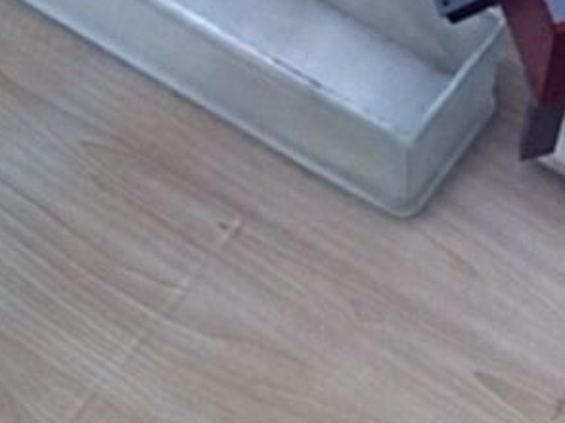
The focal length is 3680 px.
In this picture, how far from the camera is the long white box seen at (334, 12)? [metres]
approximately 2.23 m

The surface at (435, 87) — depth? [metres]
approximately 2.20 m

Straight-line distance, the long white box seen at (334, 12) to the surface at (232, 400)? [metres]
approximately 0.26 m

Determine the distance from the surface at (12, 62) to the surface at (519, 422). [metres]
approximately 0.38 m

Please report the distance between the lens and the surface at (12, 62). [metres]
approximately 2.22 m

Along the viewing direction, how far away is the surface at (186, 224)? [metres]
approximately 2.17 m

If I'm looking through this camera, how far away is the surface at (519, 422)? [metres]
approximately 2.11 m

At what distance from the camera does the surface at (341, 4) appear? [metres]
approximately 2.22 m

